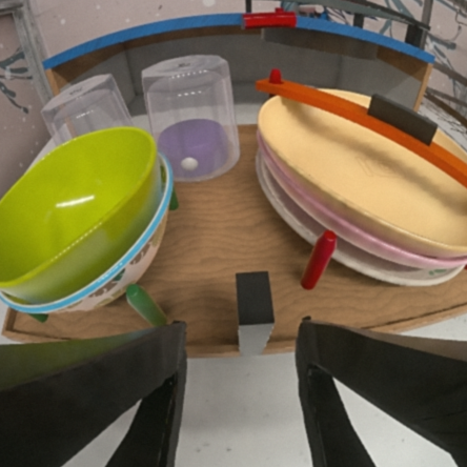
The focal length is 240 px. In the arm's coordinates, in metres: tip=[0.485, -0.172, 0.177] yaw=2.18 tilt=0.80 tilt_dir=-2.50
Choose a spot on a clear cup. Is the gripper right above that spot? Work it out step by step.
Clear cup: at (194, 85)
Spot straight below the gripper: (240, 375)
Error right in the image ≈ -0.027 m
Error up in the image ≈ 0.150 m
Image right, in the arm's axes = (cos(yaw), sin(yaw)) = (cos(2.18), sin(2.18)) = (-0.572, 0.820)
Image up, in the arm's axes = (-sin(yaw), cos(yaw)) = (-0.820, -0.572)
Move = error right · image right + error up · image up = -0.027 · (-0.572, 0.820) + 0.150 · (-0.820, -0.572) = (-0.108, -0.108) m
New position = tip + move = (0.485, -0.172) + (-0.108, -0.108) = (0.377, -0.280) m
Distance to move = √((-0.108)² + (-0.108)²) = 0.153 m
Lined up (within 0.02 m)? 0.153 ≥ 0.02, so no
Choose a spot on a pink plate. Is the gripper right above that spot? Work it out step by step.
Pink plate: at (439, 262)
Spot straight below the gripper: (240, 375)
Error right in the image ≈ 0.099 m
Error up in the image ≈ 0.031 m
Image right, in the arm's axes = (cos(yaw), sin(yaw)) = (cos(2.18), sin(2.18)) = (-0.572, 0.820)
Image up, in the arm's axes = (-sin(yaw), cos(yaw)) = (-0.820, -0.572)
Move = error right · image right + error up · image up = 0.099 · (-0.572, 0.820) + 0.031 · (-0.820, -0.572) = (-0.082, 0.063) m
New position = tip + move = (0.485, -0.172) + (-0.082, 0.063) = (0.403, -0.109) m
Distance to move = √((-0.082)² + 0.063²) = 0.103 m
Lined up (within 0.02 m)? 0.103 ≥ 0.02, so no
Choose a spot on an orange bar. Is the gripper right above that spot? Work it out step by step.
Orange bar: at (393, 126)
Spot straight below the gripper: (240, 375)
Error right in the image ≈ 0.109 m
Error up in the image ≈ 0.129 m
Image right, in the arm's axes = (cos(yaw), sin(yaw)) = (cos(2.18), sin(2.18)) = (-0.572, 0.820)
Image up, in the arm's axes = (-sin(yaw), cos(yaw)) = (-0.820, -0.572)
Move = error right · image right + error up · image up = 0.109 · (-0.572, 0.820) + 0.129 · (-0.820, -0.572) = (-0.168, 0.016) m
New position = tip + move = (0.485, -0.172) + (-0.168, 0.016) = (0.317, -0.156) m
Distance to move = √((-0.168)² + 0.016²) = 0.169 m
Lined up (within 0.02 m)? 0.169 ≥ 0.02, so no
